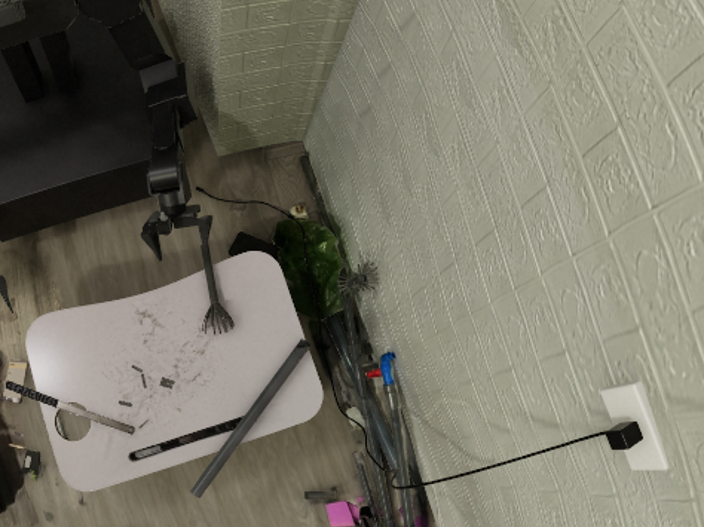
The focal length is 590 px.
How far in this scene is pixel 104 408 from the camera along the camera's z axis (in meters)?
1.134

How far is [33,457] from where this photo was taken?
1281mm

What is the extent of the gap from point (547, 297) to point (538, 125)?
22.6cm

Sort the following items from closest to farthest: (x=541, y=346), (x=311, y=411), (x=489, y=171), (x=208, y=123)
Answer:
(x=541, y=346) < (x=489, y=171) < (x=311, y=411) < (x=208, y=123)

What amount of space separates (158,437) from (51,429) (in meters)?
0.237

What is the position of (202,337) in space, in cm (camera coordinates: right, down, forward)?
(-32.0, 15.6, 122.4)

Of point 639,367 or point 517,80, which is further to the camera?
point 517,80

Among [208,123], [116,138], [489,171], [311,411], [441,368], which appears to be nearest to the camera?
[489,171]

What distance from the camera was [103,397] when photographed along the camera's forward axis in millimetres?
1141

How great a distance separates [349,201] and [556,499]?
0.904 metres

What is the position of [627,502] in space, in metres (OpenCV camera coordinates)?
(0.357, 0.303, 0.657)

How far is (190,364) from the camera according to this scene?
47.31 inches

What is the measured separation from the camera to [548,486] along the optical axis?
2.769 feet

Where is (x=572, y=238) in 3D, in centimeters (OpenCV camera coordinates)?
(26.4, -3.3, 67.4)

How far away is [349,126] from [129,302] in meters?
0.646

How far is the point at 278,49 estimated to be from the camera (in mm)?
1254

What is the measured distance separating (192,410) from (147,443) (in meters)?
0.118

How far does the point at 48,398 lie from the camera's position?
3.640 feet

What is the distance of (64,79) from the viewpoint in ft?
4.247

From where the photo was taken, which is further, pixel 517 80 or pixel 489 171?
pixel 489 171

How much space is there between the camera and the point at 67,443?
1.095m

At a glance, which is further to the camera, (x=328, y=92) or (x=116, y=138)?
(x=328, y=92)

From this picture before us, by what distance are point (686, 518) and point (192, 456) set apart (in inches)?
36.90
